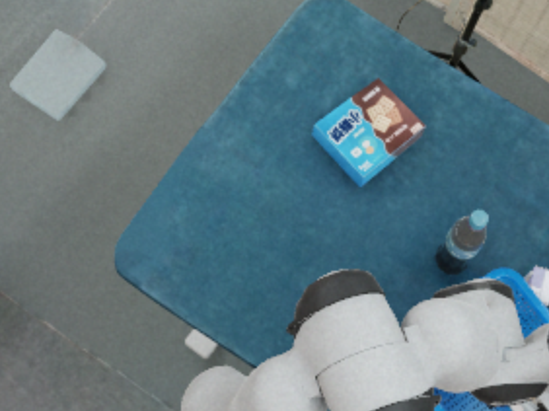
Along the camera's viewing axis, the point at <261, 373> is 1.26 m out.
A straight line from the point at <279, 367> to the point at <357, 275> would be 0.14 m long.
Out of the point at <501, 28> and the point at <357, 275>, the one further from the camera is the point at <501, 28>.
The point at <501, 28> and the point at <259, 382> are 1.84 m apart.
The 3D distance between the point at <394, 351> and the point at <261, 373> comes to 0.16 m.
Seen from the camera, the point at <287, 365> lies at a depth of 1.26 m.
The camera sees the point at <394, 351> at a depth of 1.21 m.
